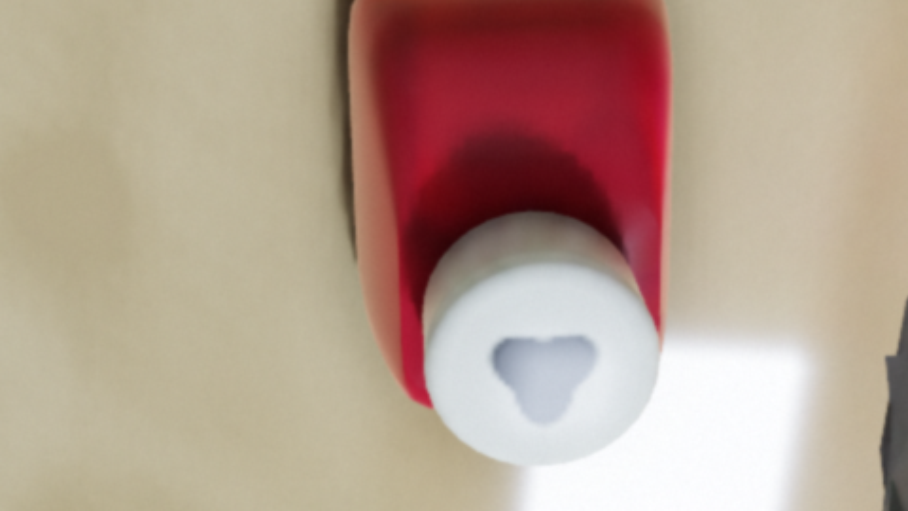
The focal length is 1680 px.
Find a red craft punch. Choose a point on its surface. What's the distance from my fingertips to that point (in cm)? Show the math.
Where the fingertips would meet: at (415, 422), depth ≈ 8.4 cm
Red craft punch: at (504, 334), depth ≈ 10.8 cm
Ahead = object depth - fingertip depth = 10.8 - 8.4 = 2.4 cm
Right of the fingertips ≈ 0.7 cm
Down from the fingertips ≈ -0.2 cm
Distance = √(ahead² + right² + down²) = √(2.4² + 0.7² + (-0.2)²) = 2.5 cm
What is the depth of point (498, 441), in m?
0.111
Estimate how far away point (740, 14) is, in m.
0.134
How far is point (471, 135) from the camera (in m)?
0.115
